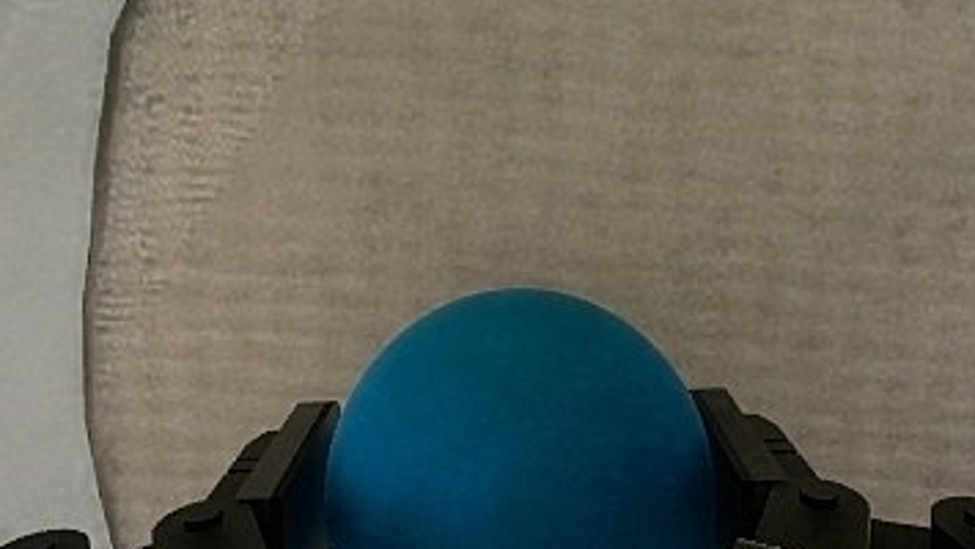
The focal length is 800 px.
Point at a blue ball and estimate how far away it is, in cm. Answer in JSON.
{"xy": [487, 492], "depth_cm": 10.4}
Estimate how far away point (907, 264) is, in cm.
20.3
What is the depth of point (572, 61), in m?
0.199
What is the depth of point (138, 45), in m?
0.199
